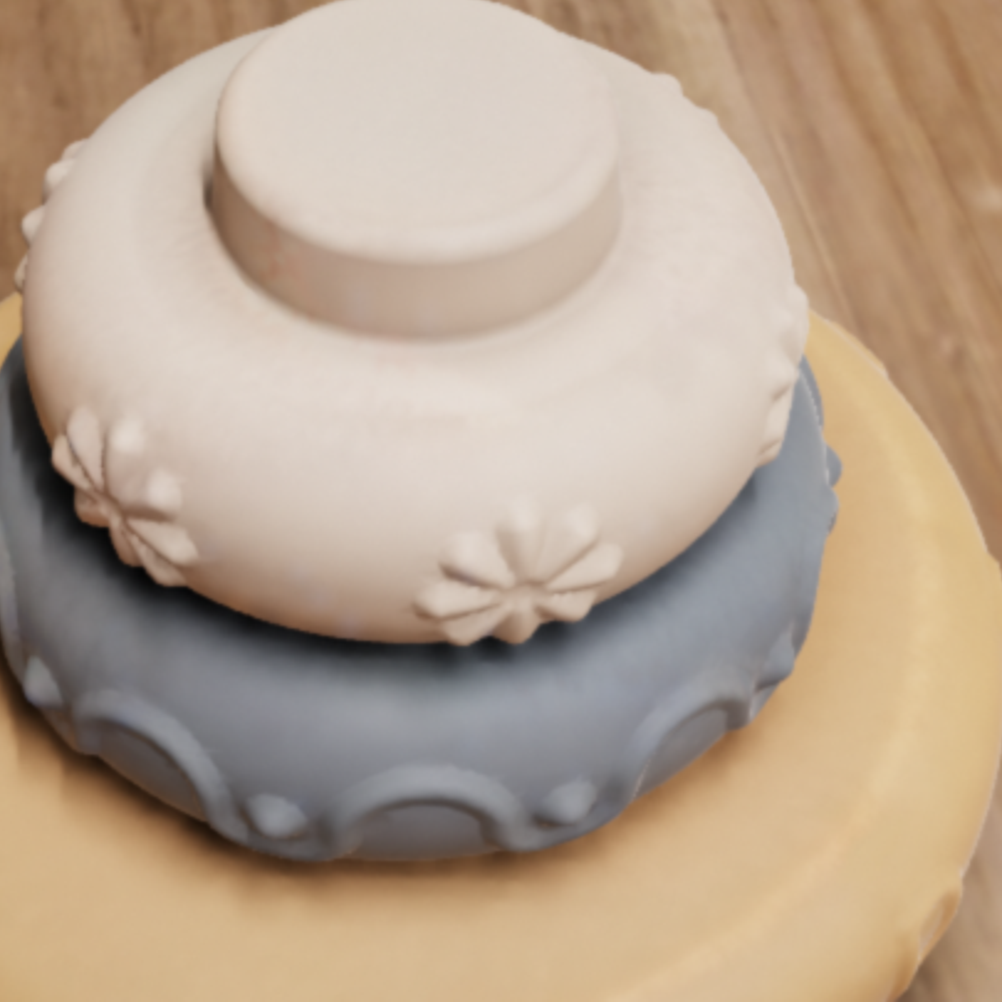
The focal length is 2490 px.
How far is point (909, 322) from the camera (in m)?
0.240
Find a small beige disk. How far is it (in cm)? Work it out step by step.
Location: (468, 290)
Endpoints: (54, 466), (764, 191)
Apparent size = √((764 − 54)² + (466 − 191)²) = 761 px
Real size ≈ 5.0 cm
Depth = focal length × real size / apparent size = 2490 × 5.0 / 761 = 16.4 cm
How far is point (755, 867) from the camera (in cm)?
17.4
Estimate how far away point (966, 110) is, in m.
0.264
